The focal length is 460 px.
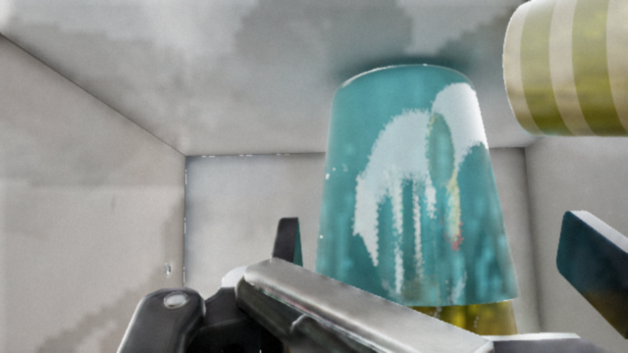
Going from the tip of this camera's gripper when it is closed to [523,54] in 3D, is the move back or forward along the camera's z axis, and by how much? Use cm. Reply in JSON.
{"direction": "back", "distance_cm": 5.2}

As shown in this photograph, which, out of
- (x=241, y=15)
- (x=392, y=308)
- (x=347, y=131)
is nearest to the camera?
(x=392, y=308)

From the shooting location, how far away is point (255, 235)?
31.6 cm

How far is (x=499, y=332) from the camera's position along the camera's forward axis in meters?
0.15

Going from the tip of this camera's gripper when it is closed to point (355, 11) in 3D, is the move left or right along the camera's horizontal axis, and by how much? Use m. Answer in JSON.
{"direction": "left", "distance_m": 0.026}

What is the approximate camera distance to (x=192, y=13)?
12.9cm

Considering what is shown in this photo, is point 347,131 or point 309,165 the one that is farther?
point 309,165

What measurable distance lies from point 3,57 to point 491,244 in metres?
0.16

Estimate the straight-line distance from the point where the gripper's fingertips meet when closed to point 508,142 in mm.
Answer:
173

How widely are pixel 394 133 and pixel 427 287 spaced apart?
0.05 m

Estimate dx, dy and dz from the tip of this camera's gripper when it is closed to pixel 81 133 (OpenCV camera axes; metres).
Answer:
(-0.131, -0.034, 0.020)

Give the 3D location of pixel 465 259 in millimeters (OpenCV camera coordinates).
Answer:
(47, 26, 144)

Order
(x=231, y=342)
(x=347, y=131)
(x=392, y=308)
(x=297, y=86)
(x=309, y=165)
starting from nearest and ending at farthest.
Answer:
(x=392, y=308)
(x=231, y=342)
(x=347, y=131)
(x=297, y=86)
(x=309, y=165)

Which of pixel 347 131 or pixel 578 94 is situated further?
pixel 347 131

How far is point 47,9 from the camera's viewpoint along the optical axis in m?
0.12

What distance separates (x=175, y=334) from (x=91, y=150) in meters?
0.13

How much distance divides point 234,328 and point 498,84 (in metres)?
0.15

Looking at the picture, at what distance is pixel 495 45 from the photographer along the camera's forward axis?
15.4cm

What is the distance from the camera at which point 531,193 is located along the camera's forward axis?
31.3 centimetres

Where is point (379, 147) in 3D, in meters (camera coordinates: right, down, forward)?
(0.022, -0.010, 0.156)

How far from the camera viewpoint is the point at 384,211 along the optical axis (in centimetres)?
15.0

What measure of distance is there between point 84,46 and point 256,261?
0.20 m

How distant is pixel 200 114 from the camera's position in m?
0.23

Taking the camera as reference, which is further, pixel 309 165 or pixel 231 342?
pixel 309 165

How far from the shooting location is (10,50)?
0.469ft

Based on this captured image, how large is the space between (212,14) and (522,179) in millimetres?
260

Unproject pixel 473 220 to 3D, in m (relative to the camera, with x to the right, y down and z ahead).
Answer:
(0.052, 0.014, 0.149)
